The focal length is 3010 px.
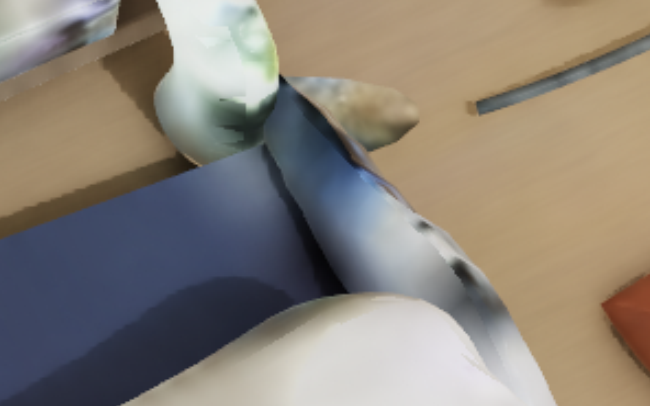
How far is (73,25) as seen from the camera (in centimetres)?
81.1

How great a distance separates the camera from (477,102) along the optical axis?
85.1 centimetres

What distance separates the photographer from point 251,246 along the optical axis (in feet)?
2.624

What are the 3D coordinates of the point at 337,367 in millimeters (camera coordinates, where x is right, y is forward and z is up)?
(3, 699, -38)

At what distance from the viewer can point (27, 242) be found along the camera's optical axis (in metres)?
0.791

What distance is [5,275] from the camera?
78.7 cm

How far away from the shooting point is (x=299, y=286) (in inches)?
31.41

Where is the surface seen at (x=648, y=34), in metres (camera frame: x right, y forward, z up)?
(0.093, 0.863, 0.049)

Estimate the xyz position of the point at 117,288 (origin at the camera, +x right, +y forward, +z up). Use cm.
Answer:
(-5.4, 79.0, -2.2)

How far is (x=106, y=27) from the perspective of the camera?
2.702 ft

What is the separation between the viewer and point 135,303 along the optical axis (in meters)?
0.789

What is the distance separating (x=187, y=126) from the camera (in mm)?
821
